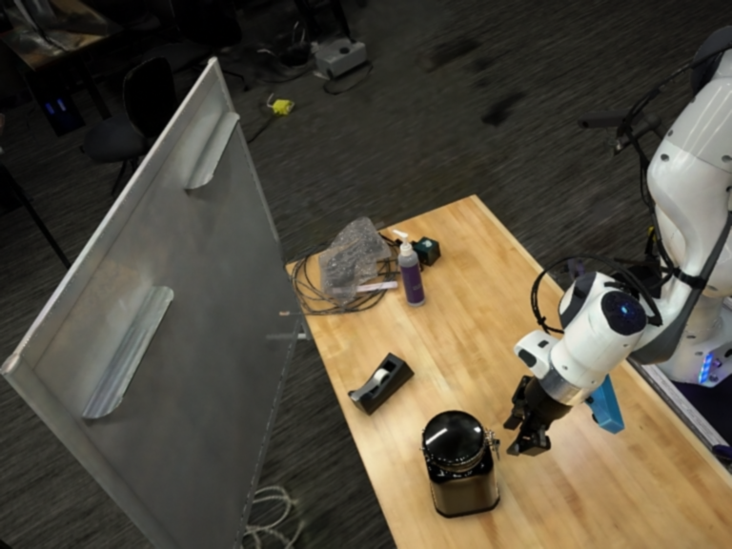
Q: Report the depth value at the black square jar @ [466, 473]. Give it in meters.
A: 1.08
Q: In this image, which is closer: the black tape dispenser @ [397, 371] or the point at [488, 283]?
A: black tape dispenser @ [397, 371]
Q: Is the small dark green box @ [434, 253] or the point at [410, 373] the nearer one?
A: point at [410, 373]
